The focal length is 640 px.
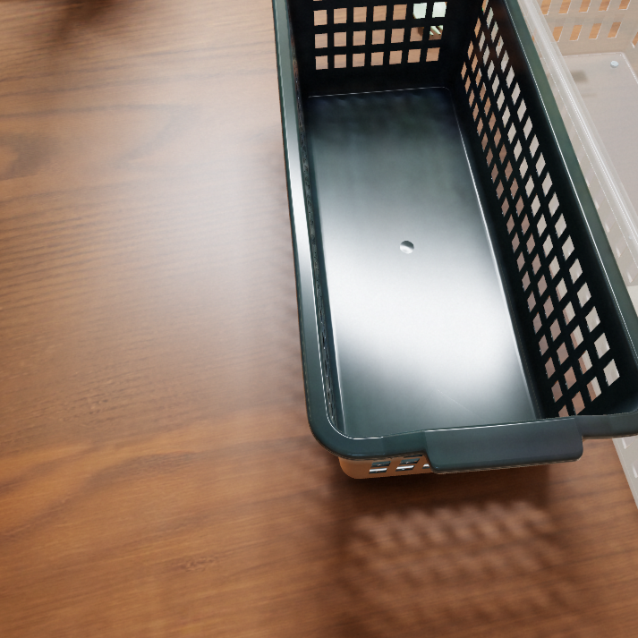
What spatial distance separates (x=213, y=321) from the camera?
1.138 feet

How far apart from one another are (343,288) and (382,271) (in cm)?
2.5

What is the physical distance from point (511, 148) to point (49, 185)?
27.2cm

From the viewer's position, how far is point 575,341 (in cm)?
33.9

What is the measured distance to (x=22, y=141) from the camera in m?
0.41

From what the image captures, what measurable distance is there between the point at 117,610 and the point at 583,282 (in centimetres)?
24.3

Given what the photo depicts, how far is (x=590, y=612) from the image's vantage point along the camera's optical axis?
27.4cm

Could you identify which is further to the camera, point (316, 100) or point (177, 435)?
point (316, 100)

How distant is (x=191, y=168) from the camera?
0.40 metres

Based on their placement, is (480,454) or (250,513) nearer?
(480,454)

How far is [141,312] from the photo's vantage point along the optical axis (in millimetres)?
350

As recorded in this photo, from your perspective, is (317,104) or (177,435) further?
(317,104)

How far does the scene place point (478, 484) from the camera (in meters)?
0.30

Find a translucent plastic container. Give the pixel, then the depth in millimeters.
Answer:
(637, 133), 408 millimeters

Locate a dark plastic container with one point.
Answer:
(396, 174)

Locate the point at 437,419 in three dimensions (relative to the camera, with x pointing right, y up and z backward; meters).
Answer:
(0.058, -0.049, -0.313)

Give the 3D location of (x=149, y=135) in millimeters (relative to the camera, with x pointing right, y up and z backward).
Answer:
(-109, 118, -415)

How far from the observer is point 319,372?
9.22 inches

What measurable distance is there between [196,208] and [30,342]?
12.0 cm
